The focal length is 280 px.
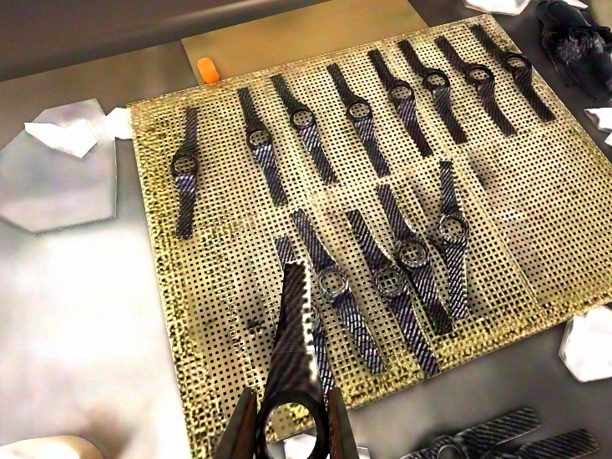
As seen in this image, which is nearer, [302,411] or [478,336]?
[302,411]

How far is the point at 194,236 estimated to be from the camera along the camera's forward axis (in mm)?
357

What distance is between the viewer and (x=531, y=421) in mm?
289

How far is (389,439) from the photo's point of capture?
292mm

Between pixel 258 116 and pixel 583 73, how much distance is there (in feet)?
1.715

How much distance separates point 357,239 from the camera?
353mm

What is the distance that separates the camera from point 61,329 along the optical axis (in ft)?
1.079

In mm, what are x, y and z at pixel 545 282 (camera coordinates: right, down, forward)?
(290, 64, 335)

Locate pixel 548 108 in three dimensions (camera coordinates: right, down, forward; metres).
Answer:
(0.363, -0.180, 0.413)

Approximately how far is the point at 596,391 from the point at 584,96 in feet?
1.430

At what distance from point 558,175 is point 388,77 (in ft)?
0.917

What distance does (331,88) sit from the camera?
1.433 ft

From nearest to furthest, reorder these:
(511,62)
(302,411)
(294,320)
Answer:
(294,320), (302,411), (511,62)

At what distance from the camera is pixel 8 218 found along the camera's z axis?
37.3 centimetres

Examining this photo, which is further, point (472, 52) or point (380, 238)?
point (472, 52)

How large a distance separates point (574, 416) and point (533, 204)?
9.66 inches

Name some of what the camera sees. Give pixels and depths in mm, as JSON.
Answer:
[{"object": "black watch strap", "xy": [322, 163], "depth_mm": 385}, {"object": "white crumpled tissue", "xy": [608, 336], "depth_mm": 313}, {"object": "translucent plastic sheet", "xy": [22, 177], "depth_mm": 394}, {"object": "striped watch strap", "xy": [300, 374], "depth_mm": 148}, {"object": "cardboard sheet", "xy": [360, 16], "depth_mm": 500}]

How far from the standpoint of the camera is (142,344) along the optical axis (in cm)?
32.3
